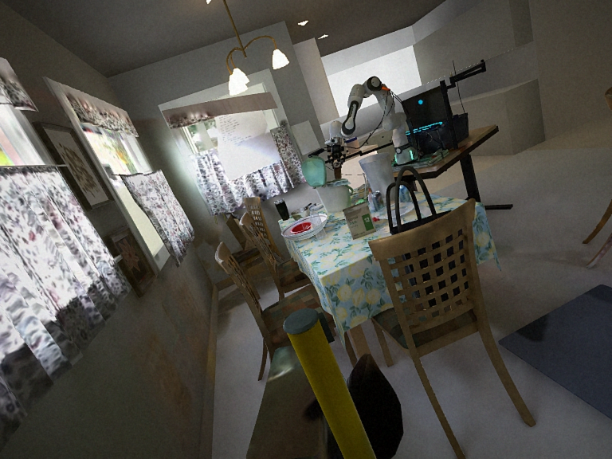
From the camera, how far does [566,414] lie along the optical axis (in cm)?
121.6

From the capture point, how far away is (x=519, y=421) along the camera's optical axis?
1.255 meters

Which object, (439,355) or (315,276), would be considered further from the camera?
(439,355)

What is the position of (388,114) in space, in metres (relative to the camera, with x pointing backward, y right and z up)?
(-2.330, 0.634, 0.886)

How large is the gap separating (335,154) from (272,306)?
1199 millimetres

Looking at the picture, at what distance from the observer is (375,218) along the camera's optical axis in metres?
1.813

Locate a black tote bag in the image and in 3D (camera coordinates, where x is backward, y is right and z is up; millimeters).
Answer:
(420,222), at (-1380, 521, 31)

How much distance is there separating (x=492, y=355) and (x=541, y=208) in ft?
7.019

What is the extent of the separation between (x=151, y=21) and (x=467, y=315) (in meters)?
2.877

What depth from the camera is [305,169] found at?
2222 millimetres

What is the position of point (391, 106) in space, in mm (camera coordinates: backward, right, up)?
(-2275, 643, 924)

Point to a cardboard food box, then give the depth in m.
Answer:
[362, 225], 1.638 m

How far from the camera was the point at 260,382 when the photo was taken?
6.593 feet

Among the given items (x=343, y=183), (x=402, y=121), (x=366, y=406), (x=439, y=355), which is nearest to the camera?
(x=366, y=406)

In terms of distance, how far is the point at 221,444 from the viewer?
5.494 feet

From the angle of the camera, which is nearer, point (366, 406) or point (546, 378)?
point (366, 406)

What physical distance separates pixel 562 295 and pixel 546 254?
19.05 inches

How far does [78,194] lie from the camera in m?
1.469

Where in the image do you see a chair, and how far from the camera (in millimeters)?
(439,328), 1288 millimeters

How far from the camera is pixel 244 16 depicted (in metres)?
2.817
